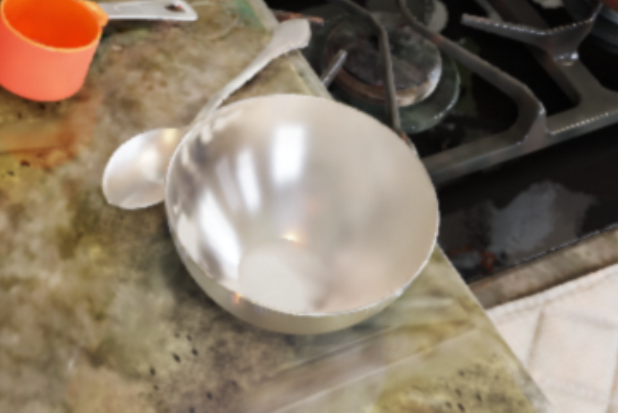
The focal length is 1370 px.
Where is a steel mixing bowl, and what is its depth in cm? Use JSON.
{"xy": [290, 249], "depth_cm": 65.8}
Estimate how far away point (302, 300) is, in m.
0.639
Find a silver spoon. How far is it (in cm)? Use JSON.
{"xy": [142, 163], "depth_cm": 68.1}
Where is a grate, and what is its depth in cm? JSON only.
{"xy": [557, 41], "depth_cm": 95.7}
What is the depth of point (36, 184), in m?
0.671
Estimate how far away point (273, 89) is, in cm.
73.1
